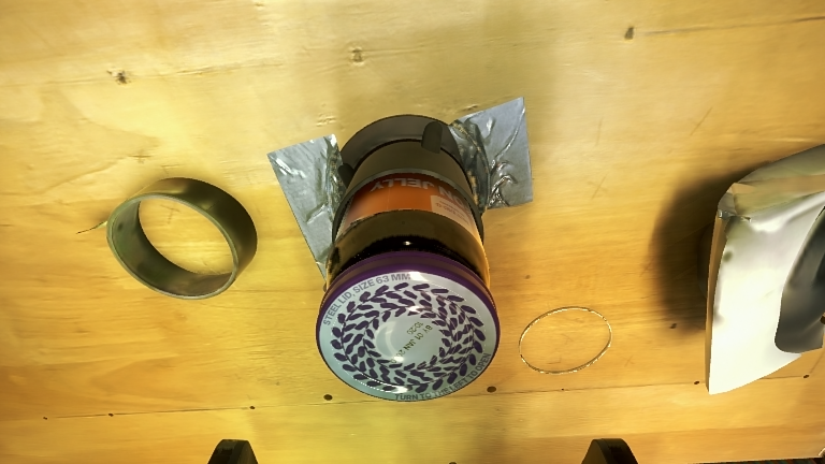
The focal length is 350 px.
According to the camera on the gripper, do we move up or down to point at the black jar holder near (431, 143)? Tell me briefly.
Should be up.
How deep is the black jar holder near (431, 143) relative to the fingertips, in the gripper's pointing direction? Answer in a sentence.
It's 13.9 cm.
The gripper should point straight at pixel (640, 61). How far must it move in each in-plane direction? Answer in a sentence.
13.0 cm to the right and 8.4 cm up should do it.
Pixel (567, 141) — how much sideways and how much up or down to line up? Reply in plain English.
9.8 cm to the right and 3.8 cm up in the end effector's frame.
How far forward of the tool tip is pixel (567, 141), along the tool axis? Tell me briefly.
16.1 cm from the fingertips.
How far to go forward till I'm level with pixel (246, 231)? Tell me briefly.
14.9 cm or so.
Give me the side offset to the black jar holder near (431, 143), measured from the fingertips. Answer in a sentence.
My estimate is 0.9 cm to the right.
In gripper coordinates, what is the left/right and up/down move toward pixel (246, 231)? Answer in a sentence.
The alignment correction needed for pixel (246, 231) in the gripper's own frame is 11.6 cm to the left and 2.2 cm down.
